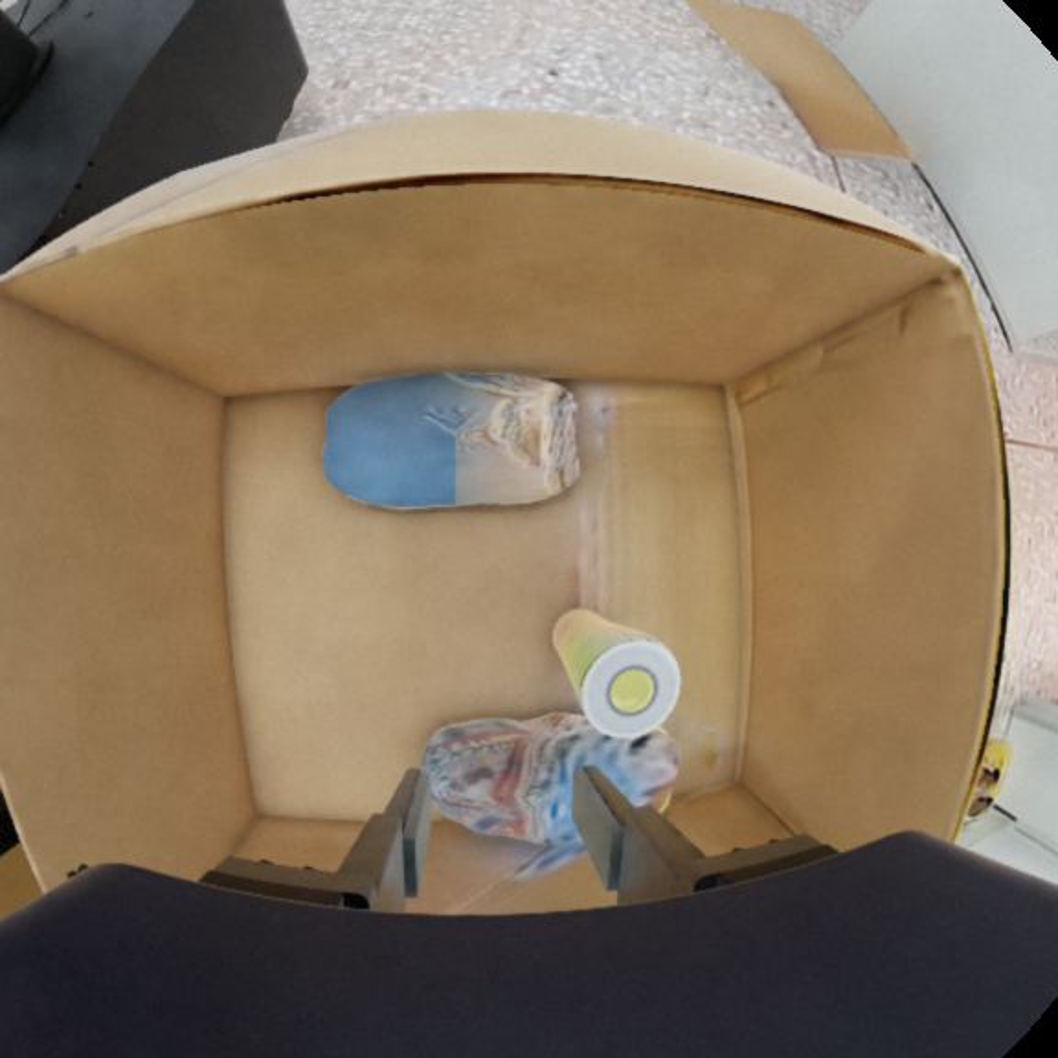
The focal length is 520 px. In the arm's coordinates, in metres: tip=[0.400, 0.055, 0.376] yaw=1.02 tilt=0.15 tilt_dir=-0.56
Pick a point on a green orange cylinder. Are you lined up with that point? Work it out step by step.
Green orange cylinder: pixel (618, 691)
Where the gripper would land: (482, 616)
Gap right in the picture ≈ 0.084 m
Gap up in the picture ≈ -0.024 m
Picture right, in the arm's axes = (cos(yaw), sin(yaw)) = (cos(1.02), sin(1.02)) = (0.523, 0.852)
Picture up, in the arm's axes = (-sin(yaw), cos(yaw)) = (-0.852, 0.523)
Move = gap right × picture right + gap up × picture up = 0.084 × (0.523, 0.852) + (-0.024) × (-0.852, 0.523) = (0.064, 0.059) m
New position = tip + move = (0.400, 0.055) + (0.064, 0.059) = (0.464, 0.114) m
Length of the move = √(0.064² + 0.059²) = 0.087 m
Lined up (within 0.02 m)? 0.087 ≥ 0.02, so no
